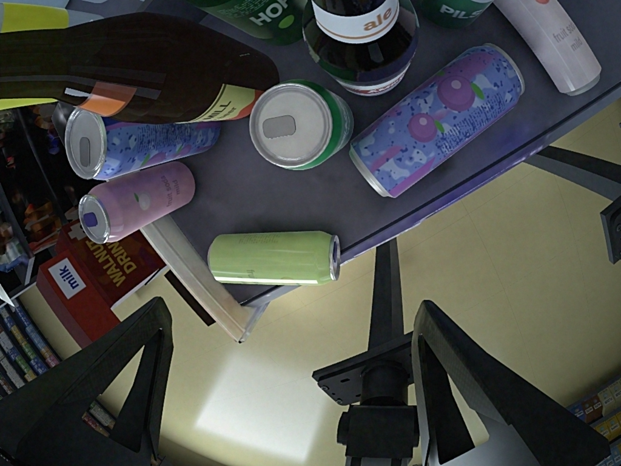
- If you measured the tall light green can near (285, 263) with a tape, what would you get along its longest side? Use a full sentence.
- The true length of the tall light green can near (285, 263), not its pixel size, is 14.7 cm.
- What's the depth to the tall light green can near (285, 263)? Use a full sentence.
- Measured from the camera, the tall light green can near (285, 263) is 29.1 cm away.
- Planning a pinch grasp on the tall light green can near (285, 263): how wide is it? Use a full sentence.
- The span of the tall light green can near (285, 263) from edge to edge is 5.6 cm.
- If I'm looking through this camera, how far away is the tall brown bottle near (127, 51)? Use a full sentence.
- The tall brown bottle near (127, 51) lies at roughly 10.0 cm from the camera.
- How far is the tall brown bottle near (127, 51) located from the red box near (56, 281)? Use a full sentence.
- The straight-line distance between the tall brown bottle near (127, 51) and the red box near (56, 281) is 123.7 cm.
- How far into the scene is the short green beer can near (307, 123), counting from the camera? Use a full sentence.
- From the viewpoint of this photo, the short green beer can near (307, 123) is 18.1 cm away.
